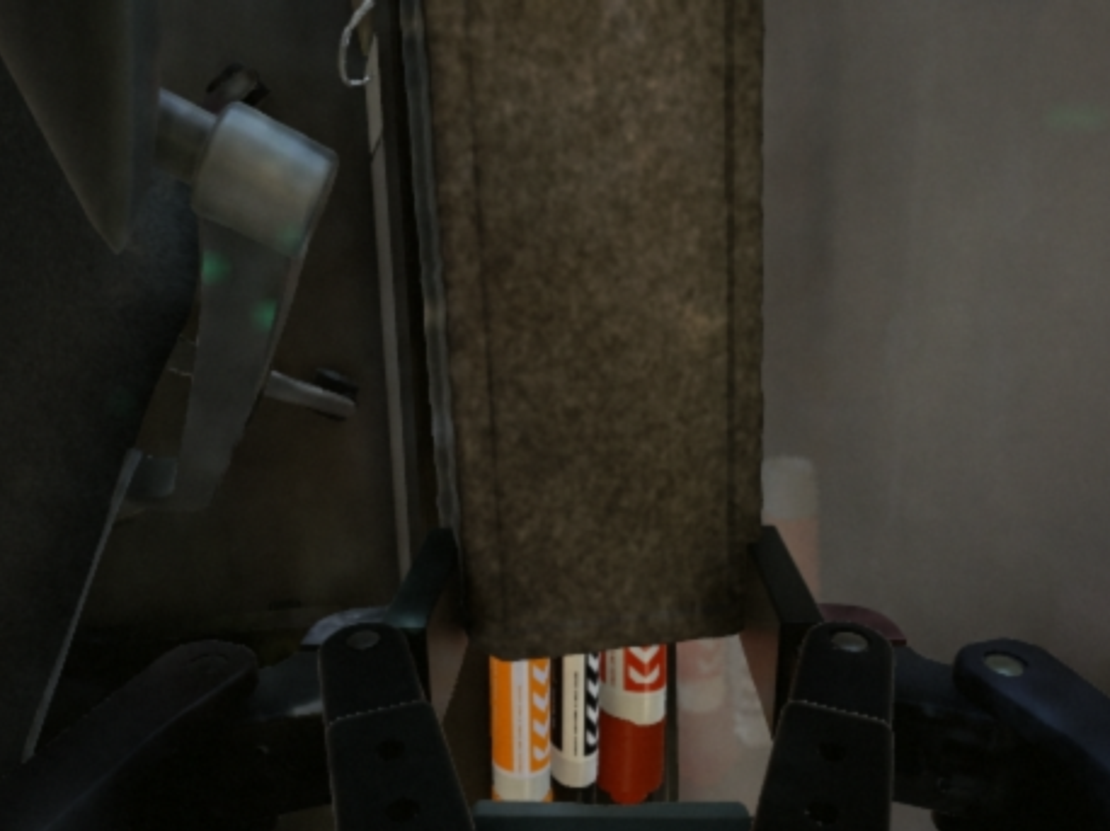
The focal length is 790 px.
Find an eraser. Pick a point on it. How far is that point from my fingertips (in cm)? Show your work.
Where the fingertips would meet: at (603, 567), depth: about 15.9 cm
Eraser: at (590, 505), depth: about 13.8 cm
Forward = object depth - fingertip depth = 13.8 - 15.9 = -2.1 cm
Right of the fingertips: about -0.2 cm
Down from the fingertips: about -1.4 cm
Straight-line distance = sqrt(forward^2 + right^2 + down^2) = sqrt((-2.1)^2 + (-0.2)^2 + (-1.4)^2) = 2.5 cm
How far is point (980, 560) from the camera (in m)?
0.133
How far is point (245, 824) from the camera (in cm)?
10.6
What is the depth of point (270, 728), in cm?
10.1
